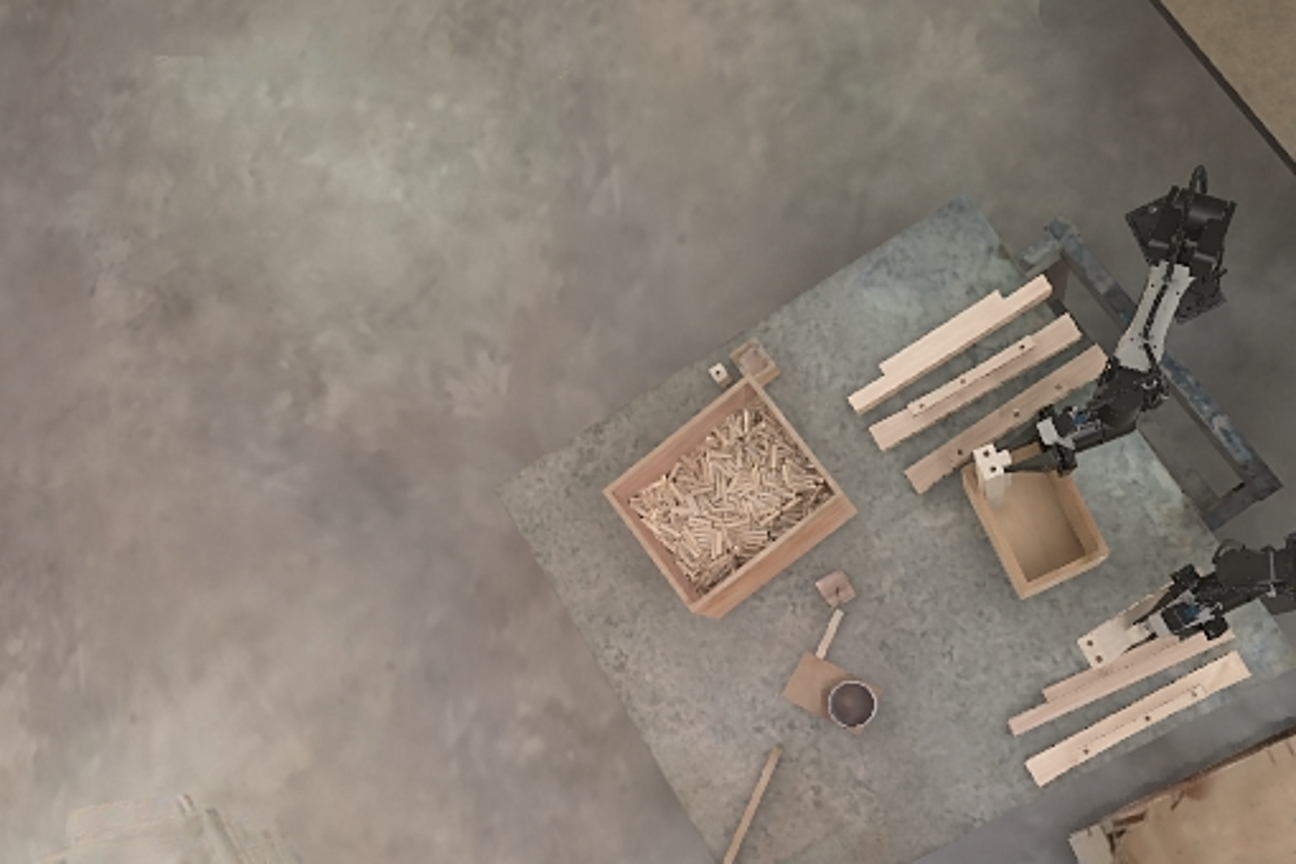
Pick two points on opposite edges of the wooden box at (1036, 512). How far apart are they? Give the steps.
Actual size ≈ 16.7 cm
Edge pixels: (988, 537), (1079, 491)
Size in the image = sqrt((1079 - 988)^2 + (537 - 491)^2) = 102 px
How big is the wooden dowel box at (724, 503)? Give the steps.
Actual size ≈ 31.1 cm
Edge pixels: (653, 559), (803, 442)
Size in the image = sqrt((803 - 653)^2 + (559 - 442)^2) = 190 px
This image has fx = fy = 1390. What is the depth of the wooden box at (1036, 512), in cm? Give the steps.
Depth = focal length * actual size / size in the image = 1390 * 16.7 / 102 = 227.6 cm
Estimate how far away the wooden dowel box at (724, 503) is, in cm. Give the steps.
Depth = focal length * actual size / size in the image = 1390 * 31.1 / 190 = 227.5 cm
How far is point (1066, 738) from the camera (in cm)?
234.1
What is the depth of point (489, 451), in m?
3.469
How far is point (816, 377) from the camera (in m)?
2.487
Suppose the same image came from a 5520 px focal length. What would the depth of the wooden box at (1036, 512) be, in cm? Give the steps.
Depth = focal length * actual size / size in the image = 5520 * 16.7 / 102 = 903.8 cm
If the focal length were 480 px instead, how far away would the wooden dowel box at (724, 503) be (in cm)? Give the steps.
Depth = focal length * actual size / size in the image = 480 * 31.1 / 190 = 78.6 cm
